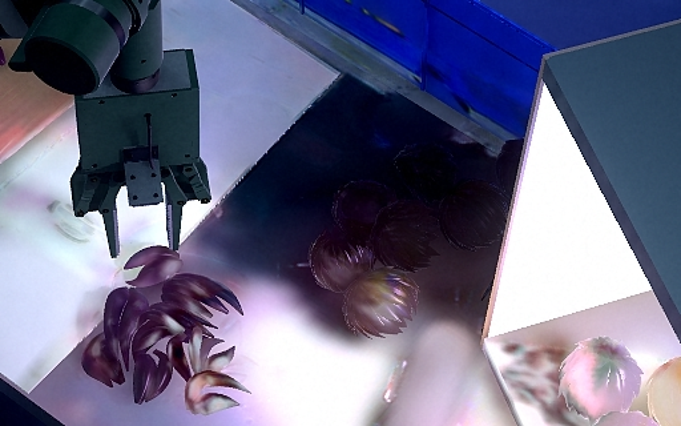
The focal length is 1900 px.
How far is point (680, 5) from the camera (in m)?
1.832
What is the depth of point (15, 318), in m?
1.599
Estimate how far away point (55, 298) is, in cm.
161.2
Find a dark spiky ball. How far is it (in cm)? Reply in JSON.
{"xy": [401, 249], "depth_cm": 159.8}
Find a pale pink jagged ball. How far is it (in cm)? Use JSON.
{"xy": [601, 370], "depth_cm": 150.3}
